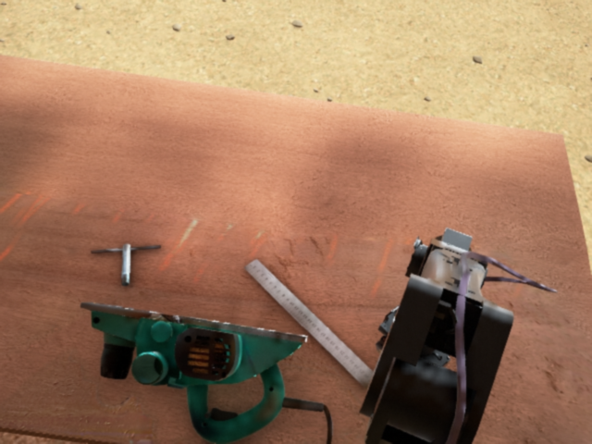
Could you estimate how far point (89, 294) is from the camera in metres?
1.011

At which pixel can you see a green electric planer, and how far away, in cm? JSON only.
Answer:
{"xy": [178, 355], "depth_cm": 80.9}

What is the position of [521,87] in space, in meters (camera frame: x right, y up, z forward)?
(0.882, 0.527, 2.577)

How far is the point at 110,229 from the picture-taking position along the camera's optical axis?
1087 millimetres

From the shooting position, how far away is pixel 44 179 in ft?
3.728

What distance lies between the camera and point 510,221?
1.160m

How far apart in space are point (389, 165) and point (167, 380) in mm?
590

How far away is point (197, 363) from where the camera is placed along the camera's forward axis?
0.809 meters

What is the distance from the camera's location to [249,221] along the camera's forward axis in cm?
111.9

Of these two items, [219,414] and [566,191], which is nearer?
[219,414]

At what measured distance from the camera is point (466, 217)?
1.157 meters

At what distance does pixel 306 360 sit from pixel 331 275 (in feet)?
0.516

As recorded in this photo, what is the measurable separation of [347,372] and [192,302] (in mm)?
259

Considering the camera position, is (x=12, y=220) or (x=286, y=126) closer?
(x=12, y=220)

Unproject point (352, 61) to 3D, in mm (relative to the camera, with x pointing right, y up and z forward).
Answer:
(223, 629, 2579)

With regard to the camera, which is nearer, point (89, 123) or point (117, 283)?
point (117, 283)

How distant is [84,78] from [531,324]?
3.069 feet

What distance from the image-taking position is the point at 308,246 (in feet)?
3.606
